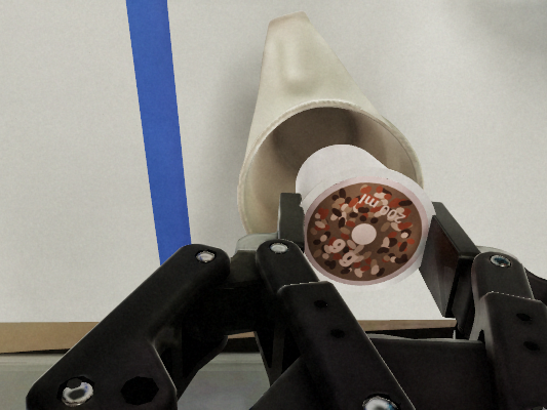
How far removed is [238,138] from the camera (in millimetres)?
308

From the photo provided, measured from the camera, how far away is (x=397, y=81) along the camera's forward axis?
0.962ft

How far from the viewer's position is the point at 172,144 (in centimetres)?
31.0

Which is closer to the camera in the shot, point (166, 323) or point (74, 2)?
point (166, 323)

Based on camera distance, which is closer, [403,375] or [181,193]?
[403,375]

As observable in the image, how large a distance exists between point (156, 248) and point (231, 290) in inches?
9.15

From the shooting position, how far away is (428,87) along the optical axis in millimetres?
295

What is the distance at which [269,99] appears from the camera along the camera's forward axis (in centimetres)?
20.3

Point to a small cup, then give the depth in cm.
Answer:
[353,195], 15.3 cm

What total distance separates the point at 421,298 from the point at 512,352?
275mm

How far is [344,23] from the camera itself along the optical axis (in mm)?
281

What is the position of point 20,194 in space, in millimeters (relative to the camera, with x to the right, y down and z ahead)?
(-171, -7, 324)

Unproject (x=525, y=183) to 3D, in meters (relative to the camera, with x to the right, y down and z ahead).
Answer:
(0.162, -0.013, 0.318)

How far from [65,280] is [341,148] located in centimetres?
25.4

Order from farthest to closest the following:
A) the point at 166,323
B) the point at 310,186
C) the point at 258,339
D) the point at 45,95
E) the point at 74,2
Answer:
the point at 45,95
the point at 74,2
the point at 310,186
the point at 258,339
the point at 166,323

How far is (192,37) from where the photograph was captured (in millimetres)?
284

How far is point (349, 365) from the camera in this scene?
82 millimetres

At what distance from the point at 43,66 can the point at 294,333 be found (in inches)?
10.50
